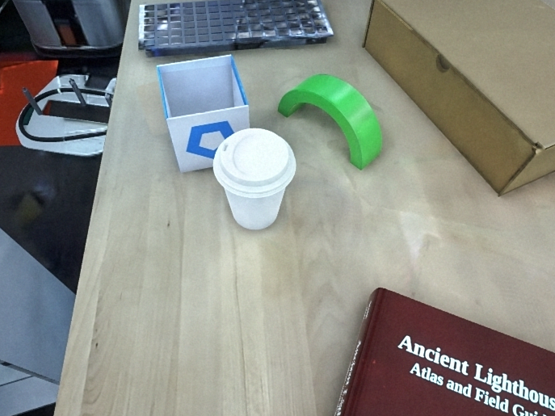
<question>Please report the distance between the lens and the green arch located at (363, 124). Answer in millimeters.</question>
<answer>480 mm</answer>
<question>distance from camera to the point at (333, 28) (millimeters)?</question>
<answer>670 mm</answer>
<question>How far into the scene is the point at (91, 220), counting from the camera (millimeters)?</question>
<answer>453 mm</answer>
<question>Tell me the distance from the viewpoint to the point at (413, 304). Answer in millimeters.</question>
<answer>373 mm</answer>
<question>How far is the point at (355, 24) from me, looking through this camera (millimeters)?</question>
<answer>678 mm</answer>
<question>What is the Euclidean distance between the point at (333, 28) and the green arch located at (363, 124) (millimeters)?</question>
<answer>275 mm</answer>
<question>How far is the point at (355, 24) from the point at (294, 248) (millimeters)?</question>
<answer>440 mm</answer>
<question>Kindly provide the distance between the point at (413, 304) and the point at (91, 220). Answer in millimeters.</question>
<answer>362 mm</answer>
